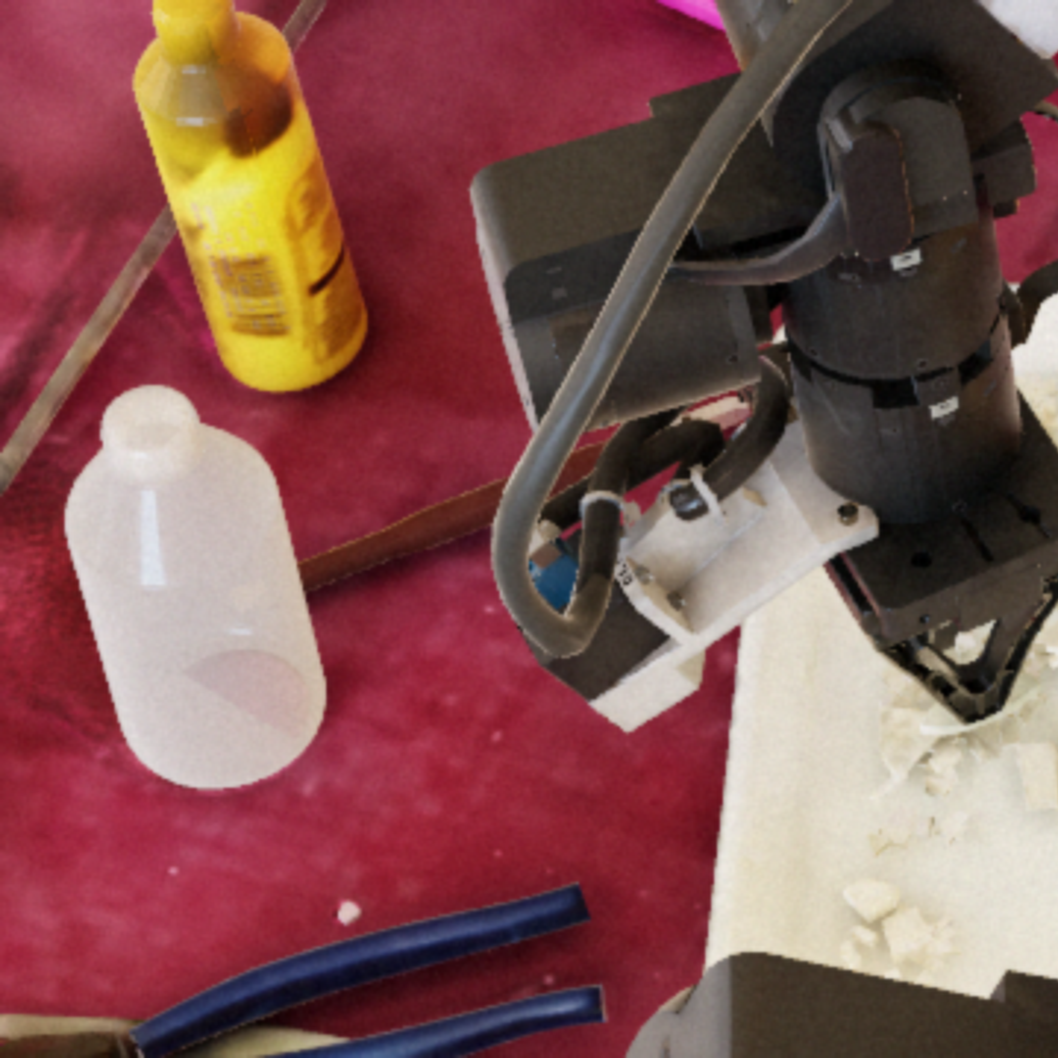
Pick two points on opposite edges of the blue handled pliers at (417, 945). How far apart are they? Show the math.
Real size ≈ 12.7 cm
Edges: (129, 1037), (581, 893)
Apparent size = √((581 - 129)² + (1037 - 893)²) = 474 px
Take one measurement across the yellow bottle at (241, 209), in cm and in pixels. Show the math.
Real size ≈ 4.5 cm
Edges: (179, 229), (328, 181)
Apparent size = √((328 - 179)² + (229 - 181)²) = 157 px
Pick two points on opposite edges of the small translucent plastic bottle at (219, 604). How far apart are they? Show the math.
Real size ≈ 5.7 cm
Edges: (97, 637), (299, 584)
Apparent size = √((299 - 97)² + (637 - 584)²) = 209 px
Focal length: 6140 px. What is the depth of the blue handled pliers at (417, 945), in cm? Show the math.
Distance = focal length × real size / apparent size = 6140 × 12.7 / 474 = 164.5 cm
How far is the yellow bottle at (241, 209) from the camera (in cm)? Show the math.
Distance = focal length × real size / apparent size = 6140 × 4.5 / 157 = 176.0 cm
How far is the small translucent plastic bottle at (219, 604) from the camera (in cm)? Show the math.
Distance = focal length × real size / apparent size = 6140 × 5.7 / 209 = 167.5 cm
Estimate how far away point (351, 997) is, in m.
1.67
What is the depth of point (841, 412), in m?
1.57
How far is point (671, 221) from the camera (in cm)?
143.0
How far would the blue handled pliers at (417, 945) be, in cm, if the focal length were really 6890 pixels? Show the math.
Distance = focal length × real size / apparent size = 6890 × 12.7 / 474 = 184.6 cm
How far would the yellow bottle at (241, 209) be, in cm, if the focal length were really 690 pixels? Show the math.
Distance = focal length × real size / apparent size = 690 × 4.5 / 157 = 19.8 cm
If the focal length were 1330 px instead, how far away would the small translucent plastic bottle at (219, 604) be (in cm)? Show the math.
Distance = focal length × real size / apparent size = 1330 × 5.7 / 209 = 36.3 cm
